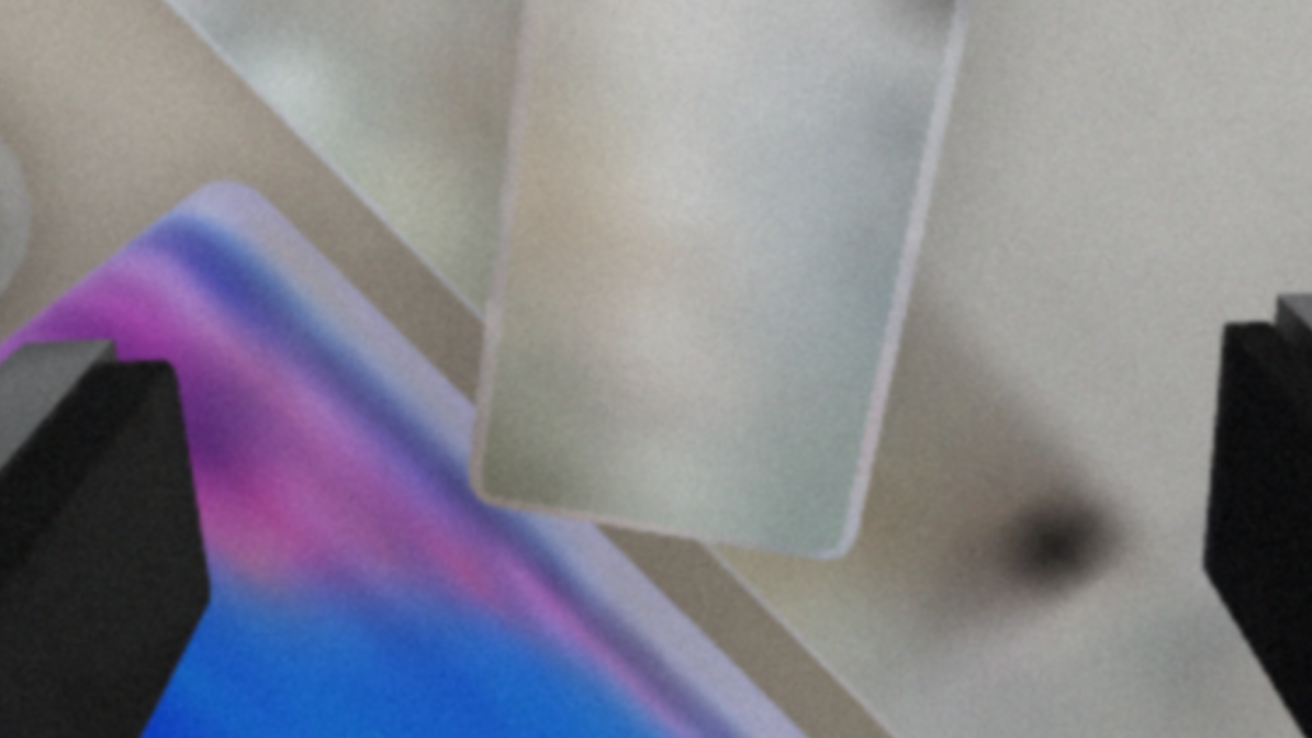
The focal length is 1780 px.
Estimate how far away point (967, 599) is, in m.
0.179
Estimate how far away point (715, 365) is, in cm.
15.5
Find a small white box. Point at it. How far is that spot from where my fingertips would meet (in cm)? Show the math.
Where the fingertips would meet: at (695, 461), depth ≈ 8.2 cm
Small white box: at (638, 236), depth ≈ 15.1 cm
Ahead = object depth - fingertip depth = 15.1 - 8.2 = 6.9 cm
Right of the fingertips ≈ -0.4 cm
Down from the fingertips ≈ -1.9 cm
Straight-line distance = √(ahead² + right² + down²) = √(6.9² + (-0.4)² + (-1.9)²) = 7.2 cm
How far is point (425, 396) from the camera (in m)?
0.170
